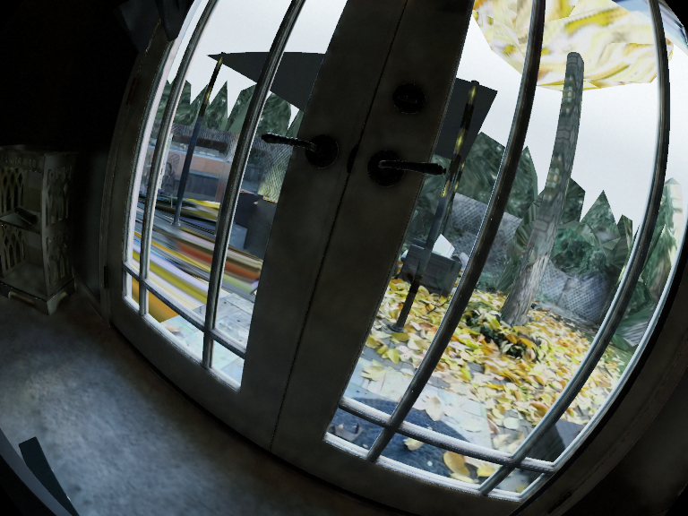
Checking the door at column 250, row 155 against the shelf at column 53, row 232, the one with less depth is the door.
In camera coordinates, the surface at column 143, row 328 has a depth of 850 mm.
The surface at column 143, row 328 and the door at column 250, row 155 are 770 mm apart.
The surface at column 324, row 387 lies at roughly 615 mm from the camera.
The real-world distance between the surface at column 324, row 387 and the shelf at column 53, row 232 is approximately 1333 mm.
Measured from the camera, the closer of the surface at column 155, row 428 and the surface at column 607, row 425 is the surface at column 607, row 425.
The estimated distance from the surface at column 155, row 428 to the surface at column 68, row 366 is 456 mm.
